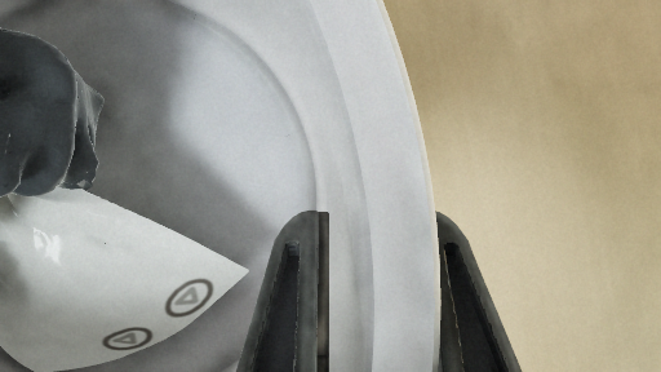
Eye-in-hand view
Which of these is closer to the viewer: the point at [333, 35] or the point at [134, 65]?
Answer: the point at [333, 35]
So how far is the point at [134, 65] from the point at [604, 20]?
Answer: 24.2 cm
What's the depth to the point at [518, 169]?
Answer: 41.5 cm
Which has the lower depth value, the point at [604, 20] or the point at [47, 258]?
Answer: the point at [47, 258]
Between the point at [22, 100] and the point at [36, 287], which is at greater depth?
Answer: the point at [36, 287]
